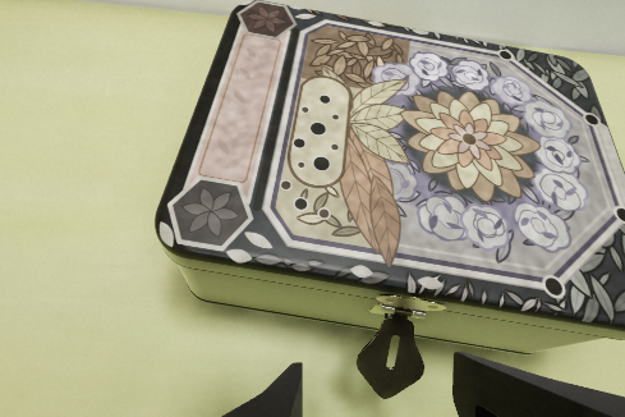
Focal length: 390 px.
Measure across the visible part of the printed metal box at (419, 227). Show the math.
Physical span ≈ 15.3 cm
Endpoints: (388, 397), (456, 36)
Span in pixels = √((456 − 388)² + (397 − 36)²) = 367 px
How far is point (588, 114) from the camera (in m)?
0.169
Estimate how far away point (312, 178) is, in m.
0.136
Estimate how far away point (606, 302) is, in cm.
12.5
